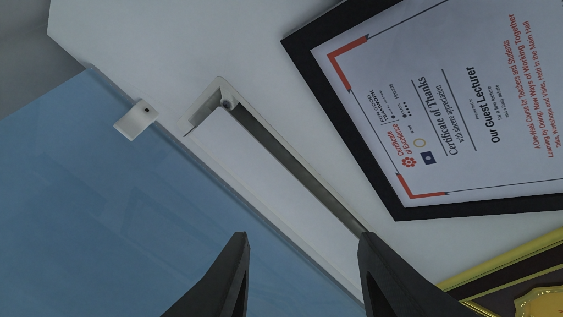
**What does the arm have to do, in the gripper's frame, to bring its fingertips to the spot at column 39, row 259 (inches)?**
Left by 10.3 inches, down by 6.4 inches, forward by 5.3 inches.

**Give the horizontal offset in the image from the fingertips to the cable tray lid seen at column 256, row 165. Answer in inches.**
Left by 1.7 inches.

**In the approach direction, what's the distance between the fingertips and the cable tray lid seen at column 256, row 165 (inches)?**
10.8 inches.

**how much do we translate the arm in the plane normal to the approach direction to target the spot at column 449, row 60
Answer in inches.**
Right by 4.7 inches, up by 1.4 inches.

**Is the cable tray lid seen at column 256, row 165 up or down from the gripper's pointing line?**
Down.

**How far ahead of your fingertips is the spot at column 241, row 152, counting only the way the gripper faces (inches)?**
10.9 inches.

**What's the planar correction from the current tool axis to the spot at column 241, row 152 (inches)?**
Left by 2.5 inches, down by 4.6 inches.

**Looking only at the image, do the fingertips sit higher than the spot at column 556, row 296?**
Yes.

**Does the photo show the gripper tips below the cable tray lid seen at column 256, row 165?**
Yes.

